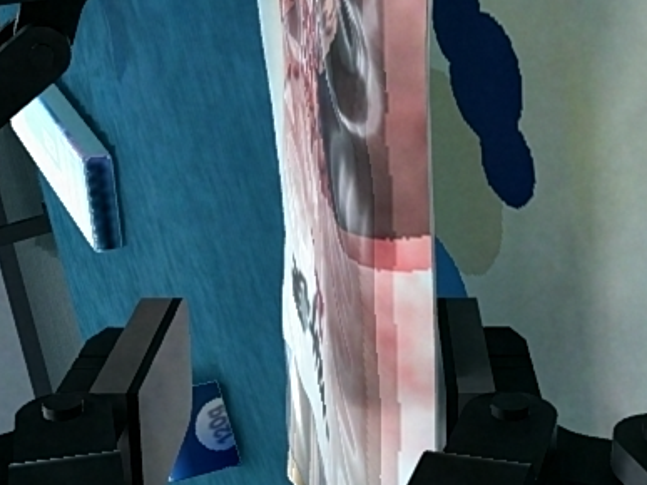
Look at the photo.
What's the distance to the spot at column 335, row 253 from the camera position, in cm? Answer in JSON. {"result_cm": 18.7}
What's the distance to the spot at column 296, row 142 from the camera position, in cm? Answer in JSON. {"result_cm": 25.4}
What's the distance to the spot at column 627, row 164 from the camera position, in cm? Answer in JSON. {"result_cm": 17.7}
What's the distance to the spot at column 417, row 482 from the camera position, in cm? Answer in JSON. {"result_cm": 13.9}
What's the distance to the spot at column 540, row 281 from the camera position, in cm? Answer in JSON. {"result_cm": 20.2}
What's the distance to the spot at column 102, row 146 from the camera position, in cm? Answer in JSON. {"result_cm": 61.5}
